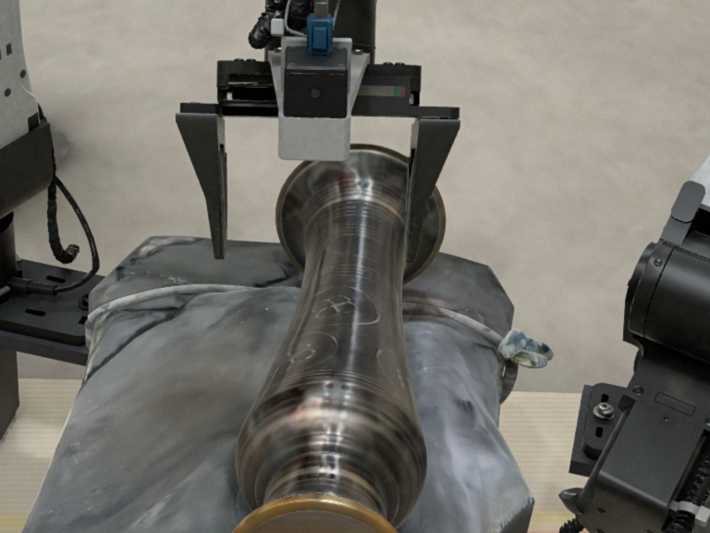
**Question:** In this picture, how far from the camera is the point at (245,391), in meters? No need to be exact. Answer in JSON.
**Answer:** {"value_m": 0.89}

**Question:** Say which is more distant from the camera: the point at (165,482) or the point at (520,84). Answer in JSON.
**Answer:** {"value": "point at (520,84)"}

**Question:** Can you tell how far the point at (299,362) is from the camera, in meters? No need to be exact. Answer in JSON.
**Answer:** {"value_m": 0.80}

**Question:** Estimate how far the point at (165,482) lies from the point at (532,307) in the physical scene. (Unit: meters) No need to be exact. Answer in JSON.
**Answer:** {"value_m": 0.66}

